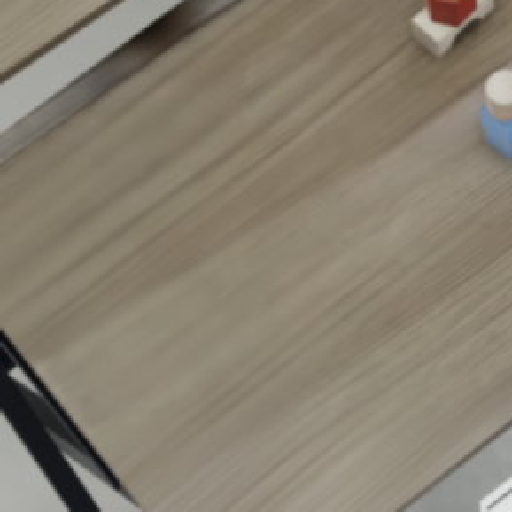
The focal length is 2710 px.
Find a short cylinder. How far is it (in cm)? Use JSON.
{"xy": [502, 93], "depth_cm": 198.6}
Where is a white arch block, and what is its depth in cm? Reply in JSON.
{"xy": [442, 34], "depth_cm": 207.1}
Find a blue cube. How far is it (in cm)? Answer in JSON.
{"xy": [511, 135], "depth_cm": 201.6}
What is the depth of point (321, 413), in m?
1.96
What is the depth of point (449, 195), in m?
2.04
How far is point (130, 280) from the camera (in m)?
2.01
